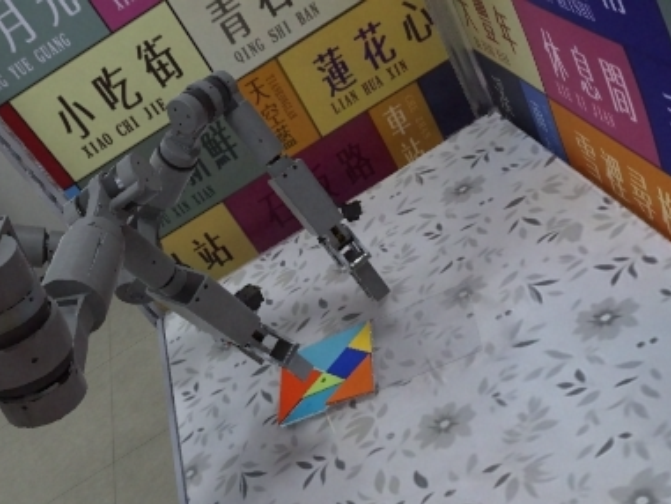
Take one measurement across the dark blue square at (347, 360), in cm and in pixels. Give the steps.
Physical span ≈ 4.9 cm
Endpoints: (333, 375), (359, 350)
Span in the image = sqrt((359 - 333)^2 + (375 - 350)^2) = 36 px
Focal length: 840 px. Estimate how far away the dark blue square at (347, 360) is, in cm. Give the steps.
Depth = focal length * physical span / span in the image = 840 * 4.9 / 36 = 114.3 cm
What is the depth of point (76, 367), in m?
0.603
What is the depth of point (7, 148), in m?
1.350
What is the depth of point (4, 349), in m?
0.543
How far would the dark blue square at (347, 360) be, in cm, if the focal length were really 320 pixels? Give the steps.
Depth = focal length * physical span / span in the image = 320 * 4.9 / 36 = 43.6 cm
